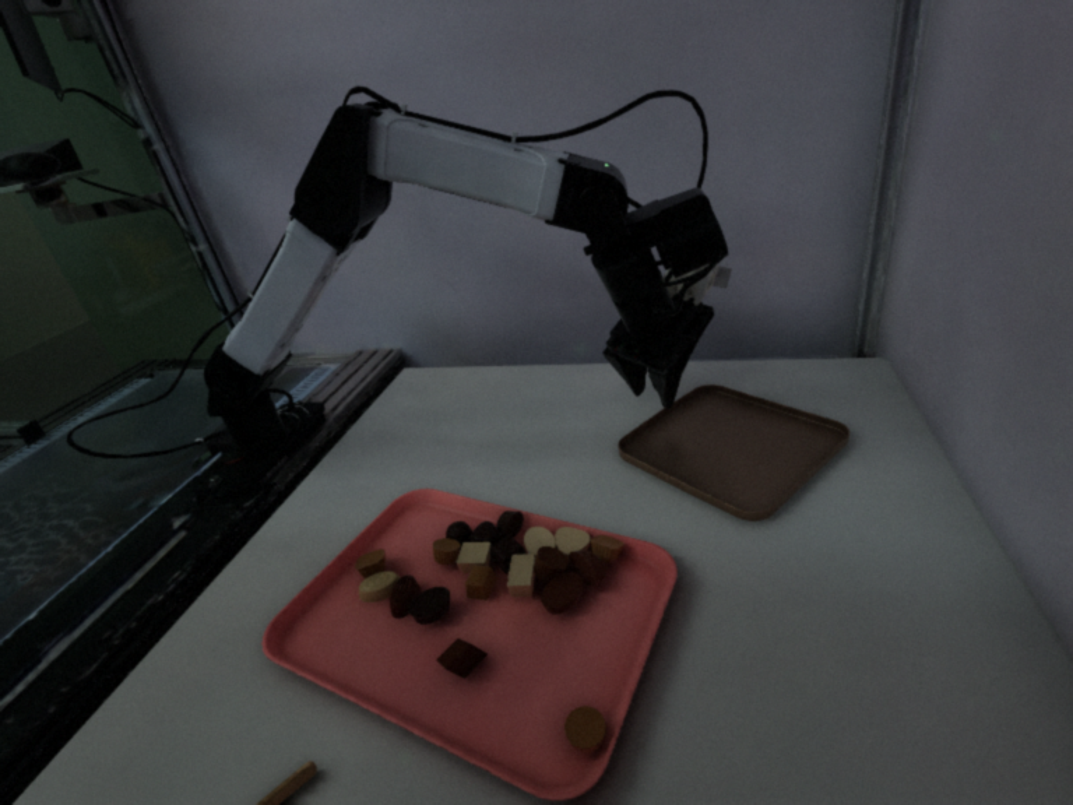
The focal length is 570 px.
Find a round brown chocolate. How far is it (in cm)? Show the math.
Pixel: (593, 728)
Endpoints: (571, 743), (600, 714)
Span in the image = sqrt((600 - 571)**2 + (743 - 714)**2) = 41 px
Actual span ~ 2.6 cm
Distance from the camera = focal length * actual span / span in the image = 570 * 2.6 / 41 = 36.1 cm
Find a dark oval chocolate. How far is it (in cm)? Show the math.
Pixel: (432, 607)
Endpoints: (410, 615), (449, 596)
Span in the image = sqrt((449 - 410)**2 + (615 - 596)**2) = 43 px
Actual span ~ 3.4 cm
Distance from the camera = focal length * actual span / span in the image = 570 * 3.4 / 43 = 45.1 cm
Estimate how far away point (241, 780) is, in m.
0.391
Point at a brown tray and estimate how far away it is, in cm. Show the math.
Pixel: (690, 439)
Endpoints: (639, 424), (811, 476)
Span in the image = sqrt((811 - 639)**2 + (476 - 424)**2) = 180 px
Actual span ~ 19.8 cm
Distance from the camera = focal length * actual span / span in the image = 570 * 19.8 / 180 = 62.7 cm
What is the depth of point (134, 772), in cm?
40.8
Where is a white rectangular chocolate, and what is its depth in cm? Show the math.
Pixel: (519, 565)
Endpoints: (521, 555), (521, 596)
Span in the image = 596 - 555 = 41 px
Actual span ~ 3.7 cm
Distance from the camera = focal length * actual span / span in the image = 570 * 3.7 / 41 = 51.4 cm
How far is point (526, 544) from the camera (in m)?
0.523
